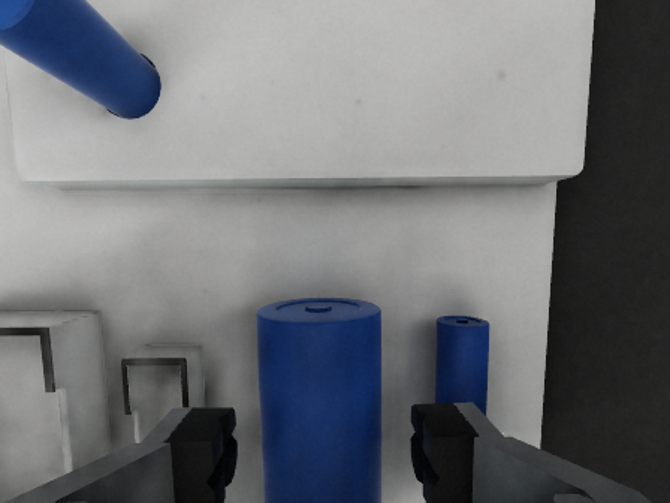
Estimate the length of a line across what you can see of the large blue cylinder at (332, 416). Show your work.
Physical span ~ 3.0 cm
Opposite edges: (260, 417), (380, 416)
Span in the image = sqrt((380 - 260)**2 + (417 - 416)**2) = 120 px
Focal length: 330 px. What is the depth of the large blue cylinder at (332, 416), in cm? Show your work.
Depth = focal length * physical span / span in the image = 330 * 3.0 / 120 = 8.2 cm
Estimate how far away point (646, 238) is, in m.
0.109
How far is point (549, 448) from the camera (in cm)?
11.7
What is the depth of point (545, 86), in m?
0.085
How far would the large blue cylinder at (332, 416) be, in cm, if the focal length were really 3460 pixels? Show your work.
Depth = focal length * physical span / span in the image = 3460 * 3.0 / 120 = 86.5 cm
